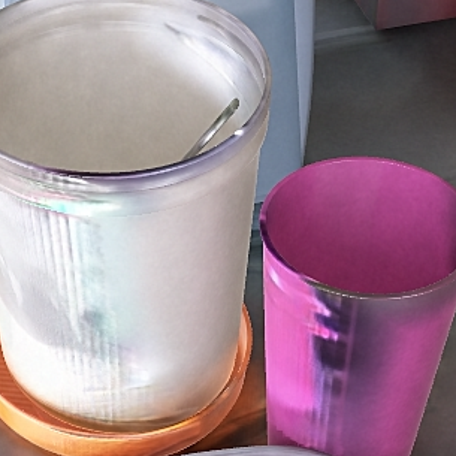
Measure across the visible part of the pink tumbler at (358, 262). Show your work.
Real size: about 12.3 cm
Opposite edges: (298, 445), (392, 160)
Apparent size = sqrt((392 - 298)^2 + (445 - 160)^2) = 300 px
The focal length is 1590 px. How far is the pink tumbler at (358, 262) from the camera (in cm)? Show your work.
Depth = focal length * real size / apparent size = 1590 * 12.3 / 300 = 65.2 cm
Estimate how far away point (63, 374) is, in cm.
70.4
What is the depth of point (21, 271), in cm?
67.2
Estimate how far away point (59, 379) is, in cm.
70.8
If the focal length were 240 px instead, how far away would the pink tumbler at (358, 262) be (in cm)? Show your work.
Depth = focal length * real size / apparent size = 240 * 12.3 / 300 = 9.8 cm
